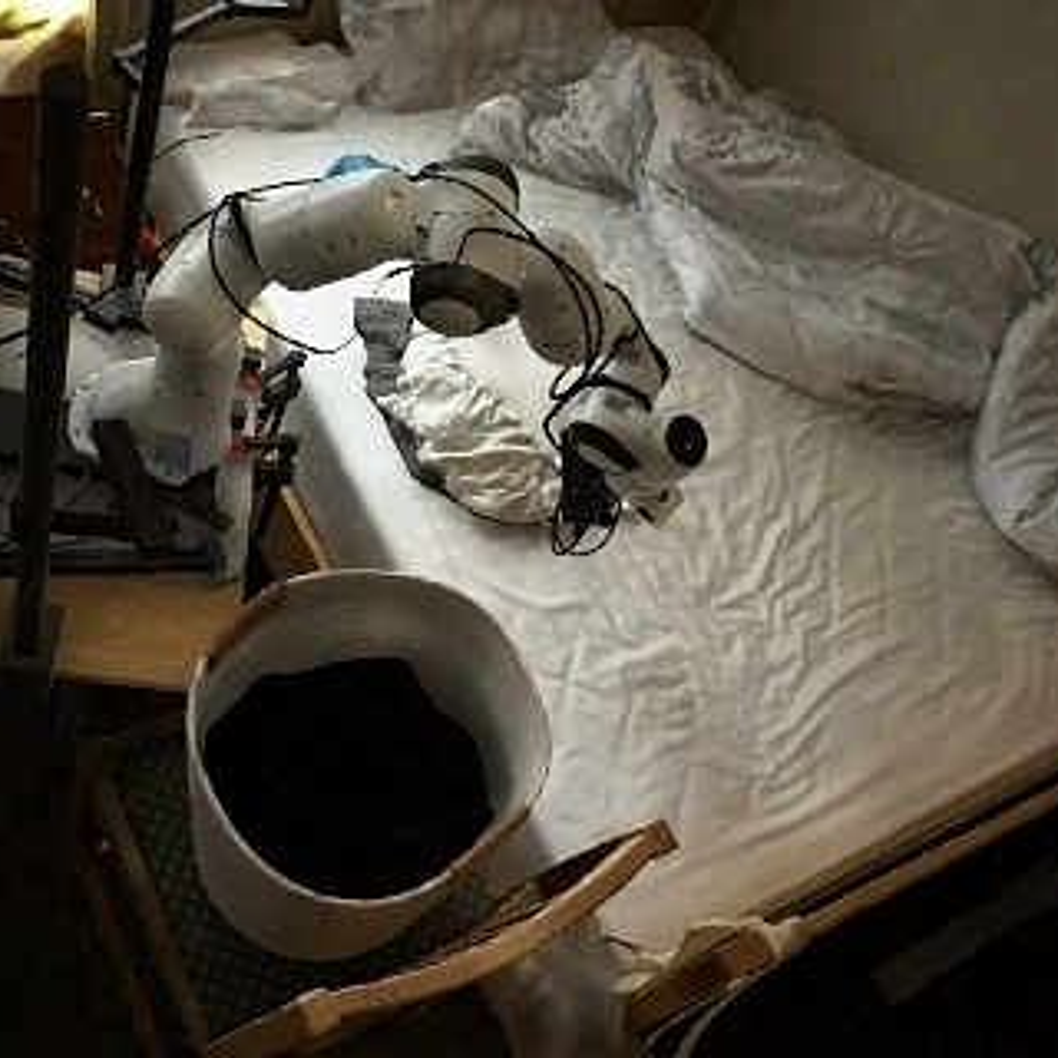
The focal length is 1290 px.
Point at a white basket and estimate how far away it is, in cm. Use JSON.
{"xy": [352, 603], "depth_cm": 161.5}
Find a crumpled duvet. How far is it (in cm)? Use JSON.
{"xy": [848, 236], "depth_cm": 253.5}
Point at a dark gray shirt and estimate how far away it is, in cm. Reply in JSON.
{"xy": [395, 335], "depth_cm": 221.1}
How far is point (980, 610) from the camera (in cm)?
235.0
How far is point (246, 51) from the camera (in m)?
2.47
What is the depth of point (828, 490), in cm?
238.8
